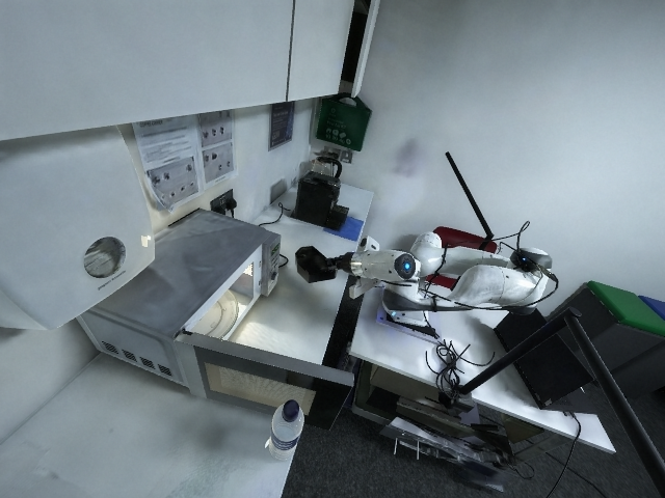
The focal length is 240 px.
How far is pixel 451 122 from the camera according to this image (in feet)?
5.231

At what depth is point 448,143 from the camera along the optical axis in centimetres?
166.2

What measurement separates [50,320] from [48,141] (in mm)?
286

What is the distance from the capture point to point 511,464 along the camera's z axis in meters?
1.162

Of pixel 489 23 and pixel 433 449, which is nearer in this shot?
pixel 433 449

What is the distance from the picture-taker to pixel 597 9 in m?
1.199

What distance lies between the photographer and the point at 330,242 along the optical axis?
129.0cm

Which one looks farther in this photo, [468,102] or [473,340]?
[468,102]

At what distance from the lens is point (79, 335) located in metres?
0.585

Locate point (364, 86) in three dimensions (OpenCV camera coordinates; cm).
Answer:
(20.8, -106.8, 160.4)

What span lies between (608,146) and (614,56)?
475 mm

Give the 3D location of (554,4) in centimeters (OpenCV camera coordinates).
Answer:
(111.2, -122.7, 122.4)

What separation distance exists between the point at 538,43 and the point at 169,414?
7.342ft

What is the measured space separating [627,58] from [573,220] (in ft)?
3.052

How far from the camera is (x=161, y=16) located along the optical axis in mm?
268

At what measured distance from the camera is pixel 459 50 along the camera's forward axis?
4.587 ft

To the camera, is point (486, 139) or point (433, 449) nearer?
point (433, 449)
